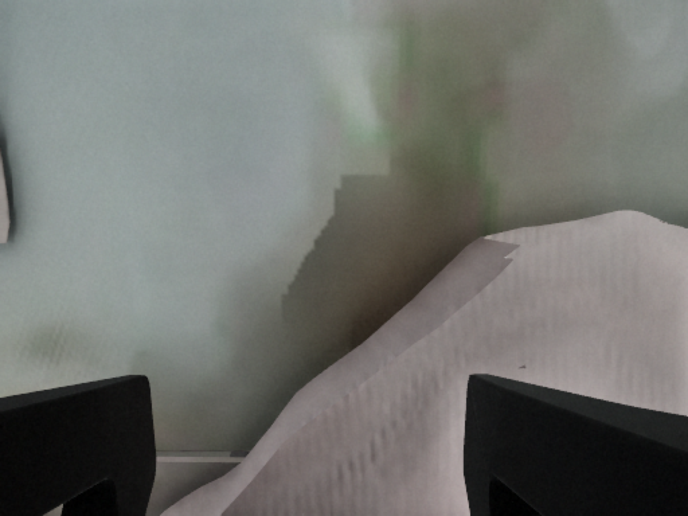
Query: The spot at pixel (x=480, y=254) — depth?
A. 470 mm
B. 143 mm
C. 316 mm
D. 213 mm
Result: B
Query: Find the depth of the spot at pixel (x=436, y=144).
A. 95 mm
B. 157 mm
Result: B
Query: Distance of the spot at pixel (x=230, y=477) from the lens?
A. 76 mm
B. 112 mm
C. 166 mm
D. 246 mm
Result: C
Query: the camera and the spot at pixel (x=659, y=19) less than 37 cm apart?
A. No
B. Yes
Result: B
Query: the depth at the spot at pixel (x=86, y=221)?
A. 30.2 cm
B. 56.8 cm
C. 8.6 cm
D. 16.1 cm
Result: D
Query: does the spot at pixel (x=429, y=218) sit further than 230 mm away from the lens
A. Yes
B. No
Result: B
